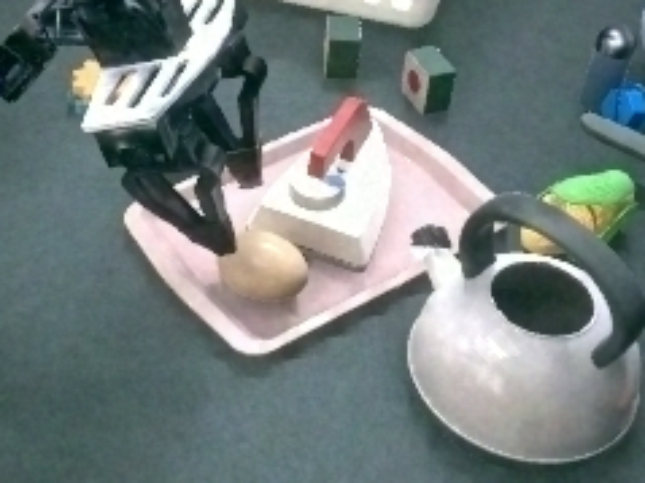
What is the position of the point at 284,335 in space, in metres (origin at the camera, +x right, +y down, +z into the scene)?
(-0.023, 0.054, 0.624)

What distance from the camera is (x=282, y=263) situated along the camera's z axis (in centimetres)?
62.4

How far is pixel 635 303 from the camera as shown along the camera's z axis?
1.782 feet

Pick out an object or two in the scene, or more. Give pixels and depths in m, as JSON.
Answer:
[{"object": "white kettle", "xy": [541, 403], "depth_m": 0.562}, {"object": "white toy iron", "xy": [335, 219], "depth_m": 0.671}, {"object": "blue grey cylinder", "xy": [603, 74], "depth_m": 0.796}, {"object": "egg", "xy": [255, 276], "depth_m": 0.625}]

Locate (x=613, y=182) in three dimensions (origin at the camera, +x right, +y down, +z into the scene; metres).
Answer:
(0.182, -0.039, 0.701)

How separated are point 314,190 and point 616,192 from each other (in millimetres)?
189

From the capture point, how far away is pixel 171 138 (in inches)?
20.25

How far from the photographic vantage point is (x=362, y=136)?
71.5 centimetres

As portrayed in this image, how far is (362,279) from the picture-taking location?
674 mm

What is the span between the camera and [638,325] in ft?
1.795

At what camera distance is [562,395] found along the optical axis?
56.1 centimetres

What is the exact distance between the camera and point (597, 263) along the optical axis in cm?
53.9
